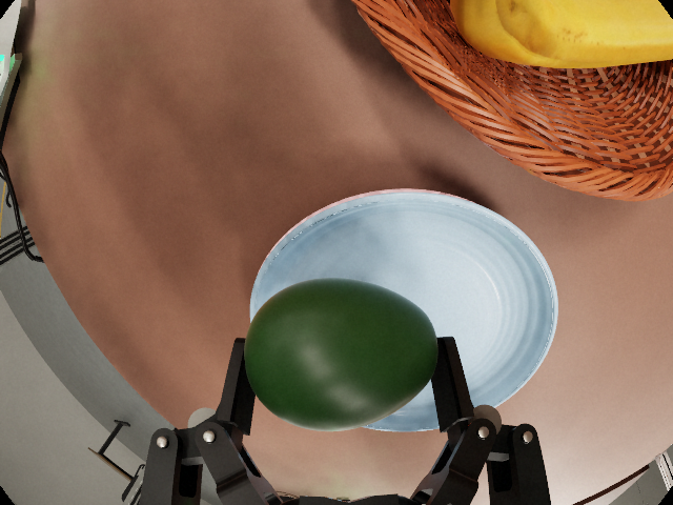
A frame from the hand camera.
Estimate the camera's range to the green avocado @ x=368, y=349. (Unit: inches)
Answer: 3.5 inches
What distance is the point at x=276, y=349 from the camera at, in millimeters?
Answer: 89 millimeters
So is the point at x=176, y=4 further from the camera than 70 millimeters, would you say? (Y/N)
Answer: Y
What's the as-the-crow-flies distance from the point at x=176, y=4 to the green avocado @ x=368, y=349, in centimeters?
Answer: 24.0 centimeters
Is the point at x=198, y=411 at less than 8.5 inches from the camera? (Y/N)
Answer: Y
